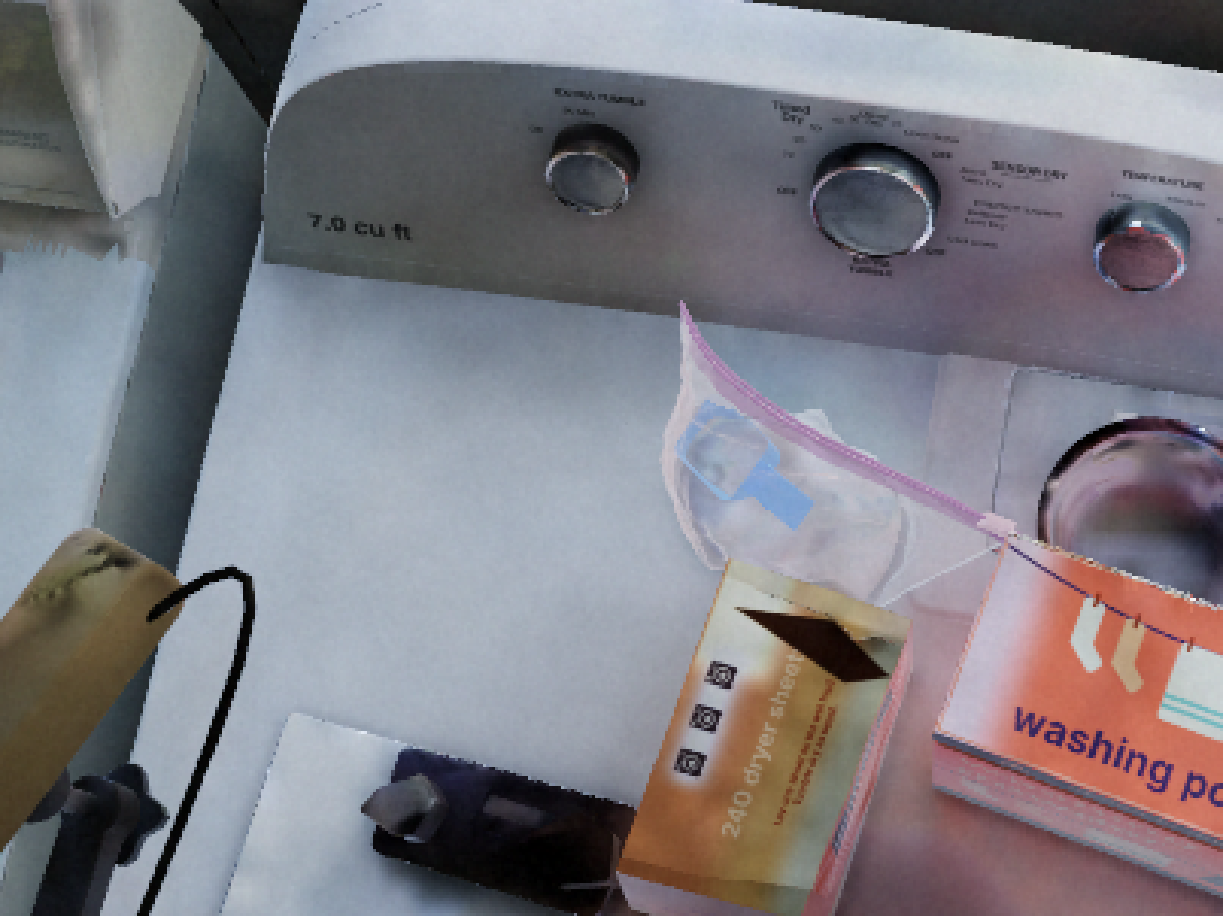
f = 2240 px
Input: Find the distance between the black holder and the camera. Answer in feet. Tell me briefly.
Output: 3.9 ft from the camera.
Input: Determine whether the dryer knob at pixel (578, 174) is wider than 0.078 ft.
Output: yes
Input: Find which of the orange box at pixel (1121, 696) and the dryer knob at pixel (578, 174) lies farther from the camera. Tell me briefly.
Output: I'd go with the dryer knob.
